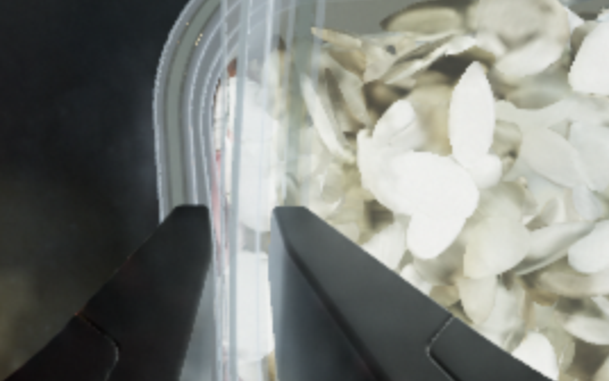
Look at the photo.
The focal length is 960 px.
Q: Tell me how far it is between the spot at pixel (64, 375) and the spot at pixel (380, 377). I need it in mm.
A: 25
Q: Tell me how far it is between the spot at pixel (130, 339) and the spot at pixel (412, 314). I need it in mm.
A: 25
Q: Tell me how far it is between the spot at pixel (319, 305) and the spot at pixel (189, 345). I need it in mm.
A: 15
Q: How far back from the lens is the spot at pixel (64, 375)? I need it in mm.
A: 73
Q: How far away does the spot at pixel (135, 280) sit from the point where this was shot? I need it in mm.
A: 92
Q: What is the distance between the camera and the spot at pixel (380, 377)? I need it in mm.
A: 76
